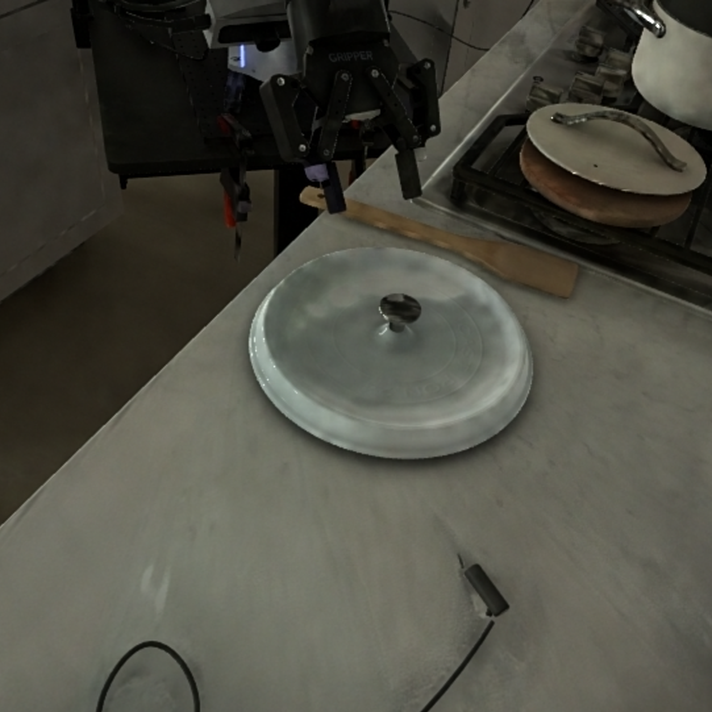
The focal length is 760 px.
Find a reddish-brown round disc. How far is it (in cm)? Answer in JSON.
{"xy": [610, 202], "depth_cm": 75.9}
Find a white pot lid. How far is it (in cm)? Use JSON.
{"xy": [631, 159], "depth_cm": 80.6}
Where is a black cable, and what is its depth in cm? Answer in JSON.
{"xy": [198, 700], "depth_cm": 43.6}
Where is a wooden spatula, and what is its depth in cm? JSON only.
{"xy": [513, 267], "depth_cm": 75.4}
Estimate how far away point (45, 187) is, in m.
1.76
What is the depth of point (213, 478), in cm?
54.3
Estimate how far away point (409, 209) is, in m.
0.81
